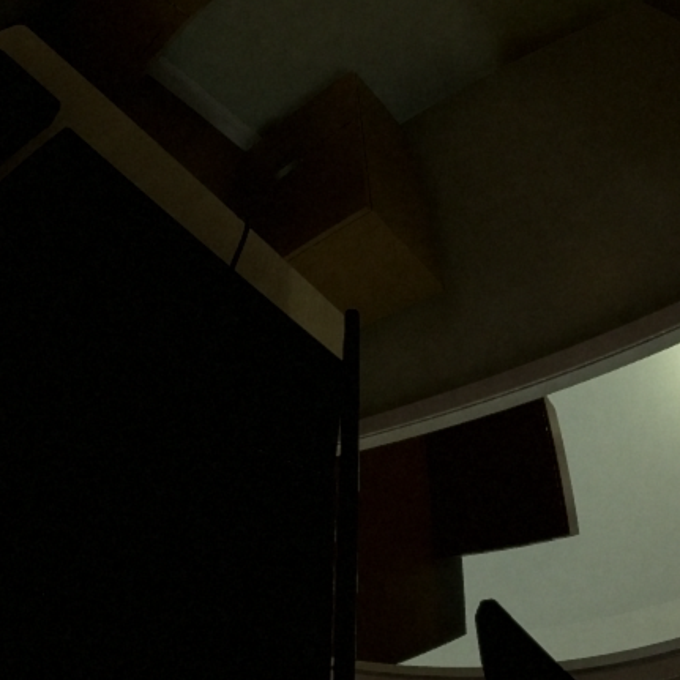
<question>Relative to the camera, is the point at (207, 620) farther off than the point at (571, 131)? Return a boolean.</question>
<answer>False</answer>
<question>Estimate the distance between the camera and the point at (324, 287). No need to be exact. Write numbers in words.</question>
<answer>One hundred thirty-three centimetres</answer>
<question>Need depth of the point at (499, 111) from the camera. No need to be exact. Write numbers in words.</question>
<answer>One hundred fifty-seven centimetres</answer>
<question>Give me the depth of the point at (51, 445). No need to be exact. Write numbers in words.</question>
<answer>Seventeen centimetres</answer>
<question>From where this photo was taken, how far away is the point at (125, 570)? No need to be exact. Write numbers in words.</question>
<answer>Seventeen centimetres</answer>
<question>If you stretched a string from the point at (125, 570) straight to the point at (51, 445), how long would it be? No need to be exact. Write numbers in words.</question>
<answer>Eight centimetres</answer>
<question>How far apart are the point at (499, 111) and the point at (571, 131) in real space, point to point? No need to be exact. Write numbers in words.</question>
<answer>Forty-three centimetres</answer>
